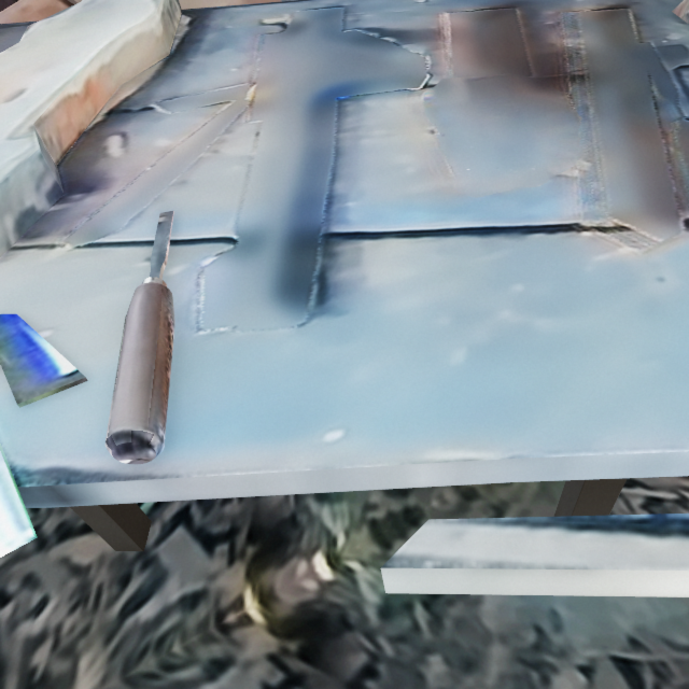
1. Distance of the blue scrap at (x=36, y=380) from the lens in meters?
The range from the camera to the blue scrap at (x=36, y=380) is 0.436 m.
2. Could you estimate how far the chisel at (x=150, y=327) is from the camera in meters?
In this image, the depth of the chisel at (x=150, y=327) is roughly 0.416 m.
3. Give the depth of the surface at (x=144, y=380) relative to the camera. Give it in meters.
Measured from the camera, the surface at (x=144, y=380) is 0.388 m away.
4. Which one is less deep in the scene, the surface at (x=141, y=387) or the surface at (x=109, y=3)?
Between the surface at (x=141, y=387) and the surface at (x=109, y=3), the one closer to the camera is the surface at (x=141, y=387).
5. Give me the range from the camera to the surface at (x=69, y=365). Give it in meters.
The distance between the lens and the surface at (x=69, y=365) is 0.441 m.
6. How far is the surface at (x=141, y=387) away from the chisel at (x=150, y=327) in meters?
Taking depth into account, the surface at (x=141, y=387) and the chisel at (x=150, y=327) are 0.049 m apart.
